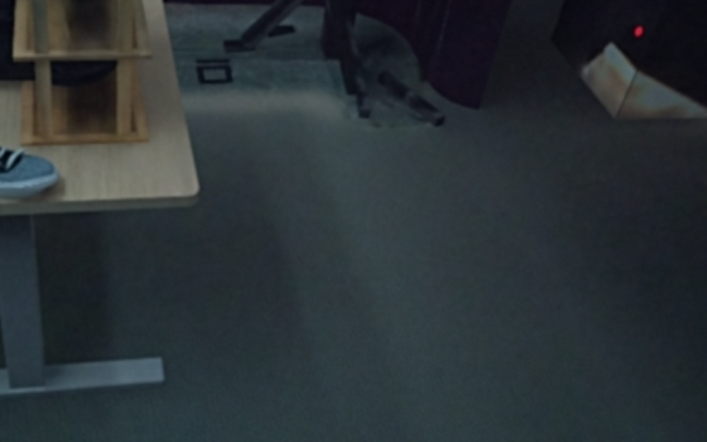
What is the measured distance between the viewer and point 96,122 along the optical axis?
1548 millimetres

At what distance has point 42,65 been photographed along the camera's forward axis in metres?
1.375

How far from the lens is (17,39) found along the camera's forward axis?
1380mm

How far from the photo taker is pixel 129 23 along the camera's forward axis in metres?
1.369

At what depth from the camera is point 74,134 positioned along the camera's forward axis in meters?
1.511

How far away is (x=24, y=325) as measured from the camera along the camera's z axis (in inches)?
63.99

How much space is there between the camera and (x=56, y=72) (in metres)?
1.586

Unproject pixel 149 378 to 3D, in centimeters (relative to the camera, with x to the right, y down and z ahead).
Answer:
(-45.9, 33.5, 183.0)

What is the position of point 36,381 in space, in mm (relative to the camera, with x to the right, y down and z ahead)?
(-675, 331, 1744)

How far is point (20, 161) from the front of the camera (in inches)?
53.64

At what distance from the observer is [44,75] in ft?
4.559
